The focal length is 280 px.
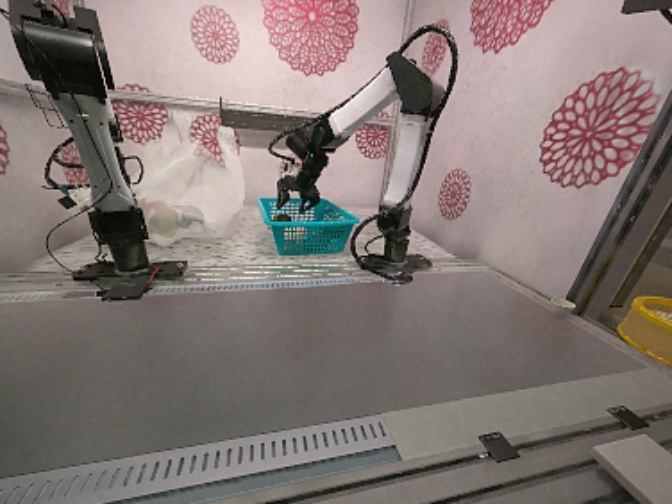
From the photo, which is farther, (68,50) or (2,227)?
(2,227)

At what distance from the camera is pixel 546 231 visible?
673mm

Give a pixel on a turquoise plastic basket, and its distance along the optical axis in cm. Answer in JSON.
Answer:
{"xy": [277, 236], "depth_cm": 72.8}

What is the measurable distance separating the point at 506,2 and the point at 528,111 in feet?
1.04

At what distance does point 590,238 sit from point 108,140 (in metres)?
0.91

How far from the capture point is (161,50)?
1.12 metres

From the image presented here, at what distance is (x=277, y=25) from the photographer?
3.906ft

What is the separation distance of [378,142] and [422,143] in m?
0.86

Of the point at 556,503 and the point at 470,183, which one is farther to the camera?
the point at 470,183

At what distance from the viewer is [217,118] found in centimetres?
124.0

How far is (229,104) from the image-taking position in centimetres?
121.1

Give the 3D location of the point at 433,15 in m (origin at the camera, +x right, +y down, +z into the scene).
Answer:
(0.361, -0.855, 1.151)

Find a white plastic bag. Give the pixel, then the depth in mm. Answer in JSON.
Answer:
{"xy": [184, 179], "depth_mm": 771}

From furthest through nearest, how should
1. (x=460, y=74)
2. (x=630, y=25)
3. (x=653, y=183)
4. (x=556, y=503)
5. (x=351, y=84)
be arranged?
(x=351, y=84) → (x=460, y=74) → (x=630, y=25) → (x=653, y=183) → (x=556, y=503)

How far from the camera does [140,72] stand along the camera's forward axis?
112.7 centimetres

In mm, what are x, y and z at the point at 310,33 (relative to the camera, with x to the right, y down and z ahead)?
(-106, -850, 1224)

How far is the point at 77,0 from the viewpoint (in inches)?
39.58

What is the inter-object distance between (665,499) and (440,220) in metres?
0.91

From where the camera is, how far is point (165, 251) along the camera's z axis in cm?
75.1
